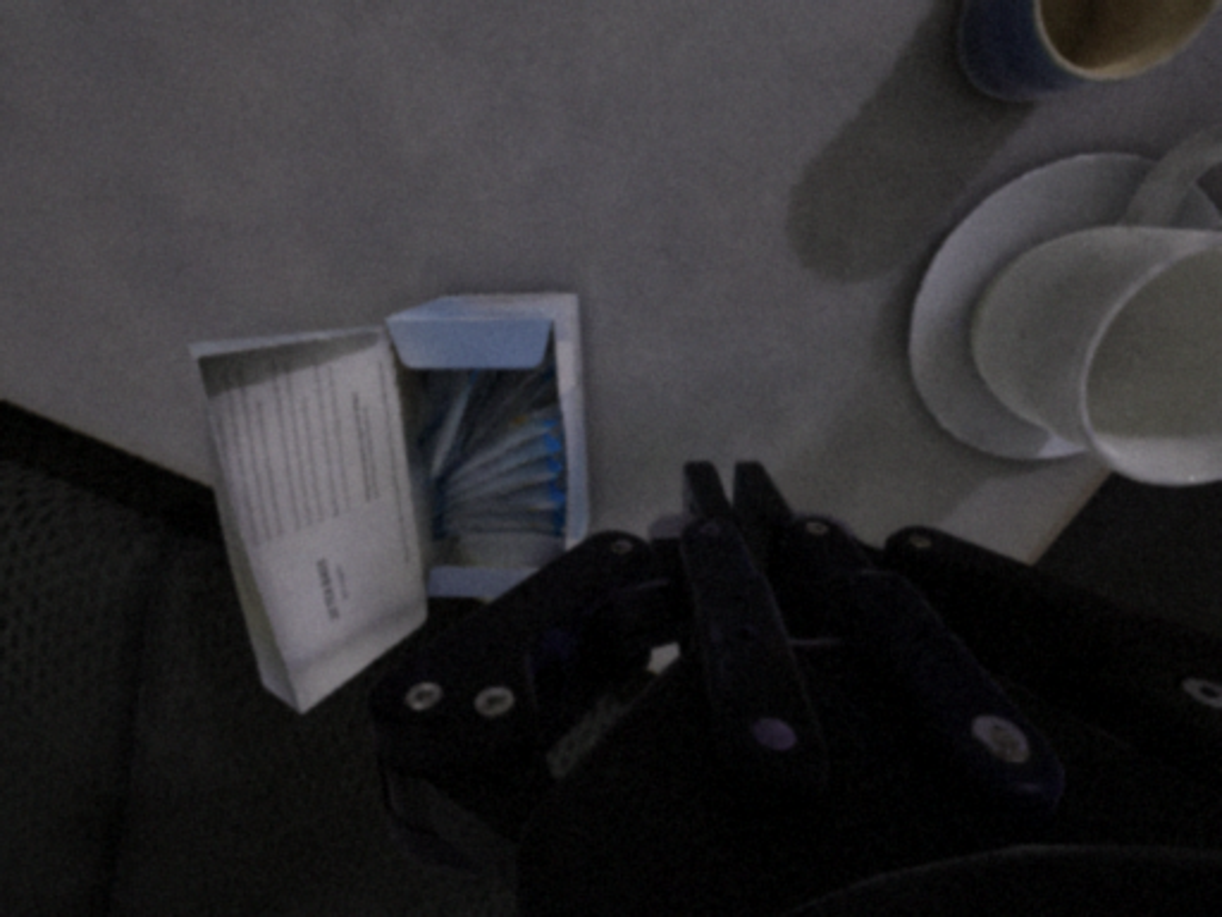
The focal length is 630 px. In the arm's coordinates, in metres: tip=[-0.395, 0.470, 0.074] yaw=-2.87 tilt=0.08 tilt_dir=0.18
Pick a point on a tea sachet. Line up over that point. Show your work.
Tea sachet: at (468, 457)
Where the gripper would land: (686, 356)
Error right in the image: about -0.096 m
Error up in the image: about -0.028 m
Image right, in the arm's axes = (cos(yaw), sin(yaw)) = (cos(-2.87), sin(-2.87)) = (-0.963, -0.268)
Image up, in the arm's axes = (-sin(yaw), cos(yaw)) = (0.268, -0.963)
Move = error right * image right + error up * image up = -0.096 * (-0.963, -0.268) + (-0.028) * (0.268, -0.963) = (0.085, 0.053) m
New position = tip + move = (-0.395, 0.470) + (0.085, 0.053) = (-0.310, 0.523) m
Length of the move = sqrt(0.085^2 + 0.053^2) = 0.100 m
Lined up to begin with (within 0.02 m)? 0.100 >= 0.02, so no
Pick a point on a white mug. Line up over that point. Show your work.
White mug: at (1099, 316)
Where the gripper would land: (686, 356)
Error right in the image: about 0.131 m
Error up in the image: about 0.038 m
Image right, in the arm's axes = (cos(yaw), sin(yaw)) = (cos(-2.87), sin(-2.87)) = (-0.963, -0.268)
Image up, in the arm's axes = (-sin(yaw), cos(yaw)) = (0.268, -0.963)
Move = error right * image right + error up * image up = 0.131 * (-0.963, -0.268) + 0.038 * (0.268, -0.963) = (-0.116, -0.072) m
New position = tip + move = (-0.395, 0.470) + (-0.116, -0.072) = (-0.511, 0.398) m
Length of the move = sqrt((-0.116)^2 + (-0.072)^2) = 0.137 m
Lined up to begin with (within 0.02 m)? 0.137 >= 0.02, so no
